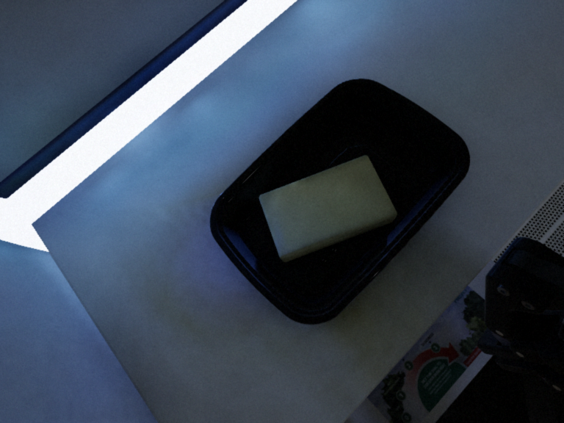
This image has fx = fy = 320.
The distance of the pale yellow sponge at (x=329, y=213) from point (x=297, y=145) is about 7.8 cm.
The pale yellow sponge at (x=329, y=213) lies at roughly 29.2 cm from the camera.
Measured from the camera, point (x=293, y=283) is 30.1 cm away.
